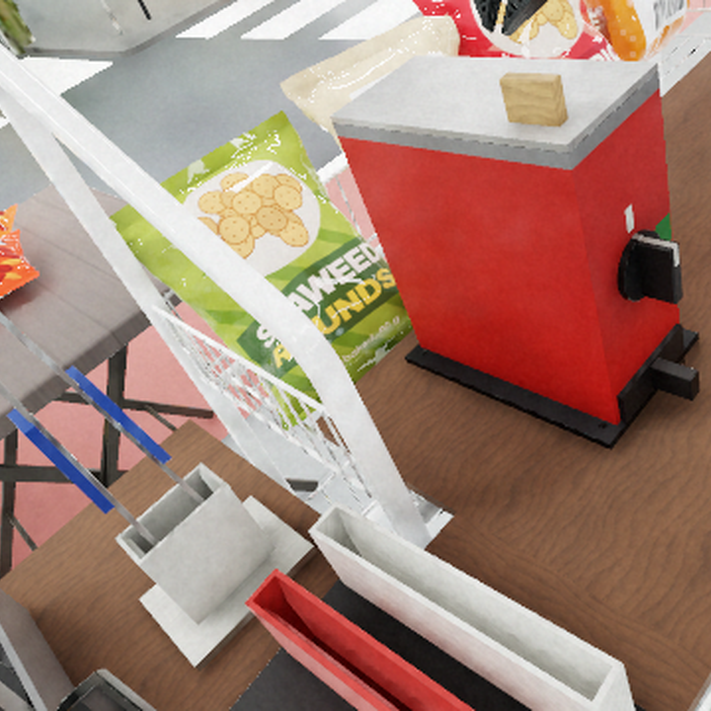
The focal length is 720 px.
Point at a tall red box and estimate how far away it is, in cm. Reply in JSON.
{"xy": [528, 174], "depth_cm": 33.8}
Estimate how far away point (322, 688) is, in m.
0.364
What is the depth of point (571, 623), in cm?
35.4
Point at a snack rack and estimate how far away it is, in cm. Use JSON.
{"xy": [14, 89], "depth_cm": 40.4}
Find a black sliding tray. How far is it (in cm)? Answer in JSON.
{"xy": [650, 374], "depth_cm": 42.7}
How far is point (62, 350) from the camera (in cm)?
109.5
